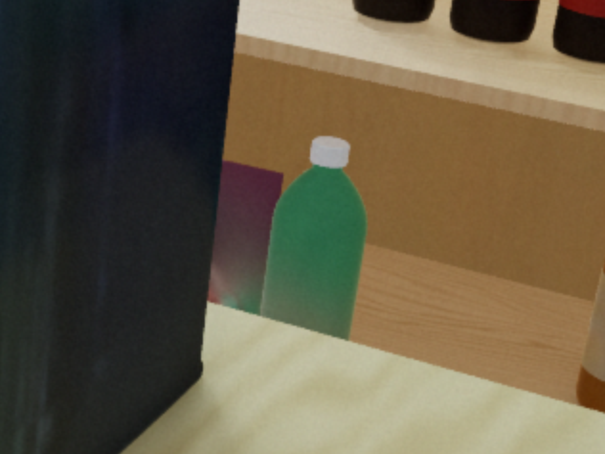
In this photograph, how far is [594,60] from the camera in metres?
1.094

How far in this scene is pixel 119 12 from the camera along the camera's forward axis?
0.236m

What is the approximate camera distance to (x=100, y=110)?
0.239 m

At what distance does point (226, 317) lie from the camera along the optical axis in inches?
13.95

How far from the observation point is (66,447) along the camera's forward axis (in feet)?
0.852

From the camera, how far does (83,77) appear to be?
0.230m

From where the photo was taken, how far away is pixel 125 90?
24.6 centimetres

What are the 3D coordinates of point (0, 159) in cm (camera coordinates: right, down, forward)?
(-4.8, -1.1, 21.2)

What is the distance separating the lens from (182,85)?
269 millimetres

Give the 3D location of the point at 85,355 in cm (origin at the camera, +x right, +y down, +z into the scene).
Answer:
(-4.2, 2.5, 25.7)

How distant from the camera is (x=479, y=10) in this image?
1.112 metres

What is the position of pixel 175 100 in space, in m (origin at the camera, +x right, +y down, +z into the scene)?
(-0.025, -0.025, 0.268)
